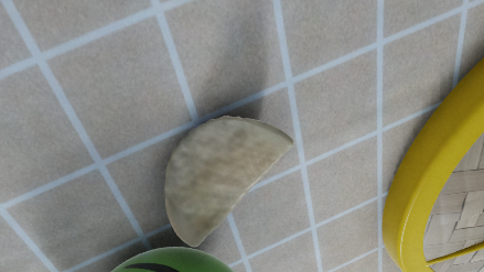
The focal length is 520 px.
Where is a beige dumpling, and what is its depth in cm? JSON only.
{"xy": [204, 172], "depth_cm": 19.2}
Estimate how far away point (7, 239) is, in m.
0.20
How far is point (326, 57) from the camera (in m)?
0.20
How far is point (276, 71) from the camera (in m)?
0.19
